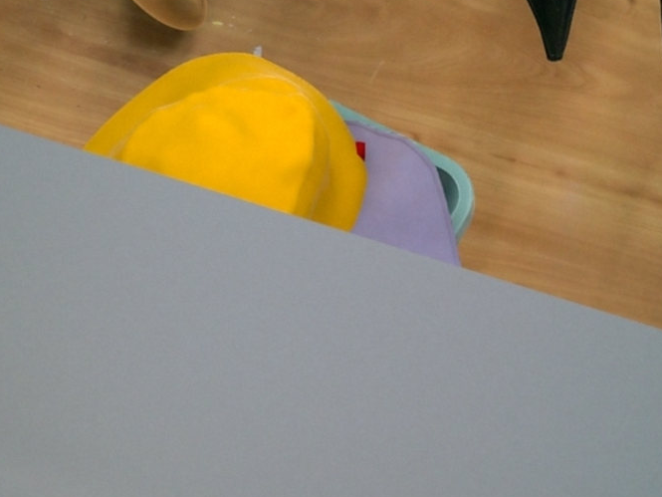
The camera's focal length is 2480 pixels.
1. How far from the camera would you say the surface at (367, 93) is? [meters] Reply in plain English.
Approximately 1.93 m.
2. Straight-line distance, the surface at (615, 3) to the surface at (567, 201)? [meters] Reply in plain English.
Looks like 0.18 m.
3. How far into the scene is the surface at (598, 141), counting from the camera? [meters] Reply in plain English.
I'd estimate 1.90 m.
4. Is the surface at (567, 201) in excess of 2.4 m from the lens?
No
5. Of the surface at (78, 90) and the surface at (420, 221), which lies nearer to the camera? Reply in plain English.
the surface at (420, 221)
6. In this picture, how far from the camera is the surface at (446, 167)? [meters] Reply in plain English.
Close to 1.74 m.
7. depth from camera for the surface at (615, 3)
[meters] Reply in plain English.
1.95 m, roughly.
8. Estimate the distance that separates the surface at (78, 90) and the surface at (420, 221). [meters] Reply in plain English.
About 0.38 m.
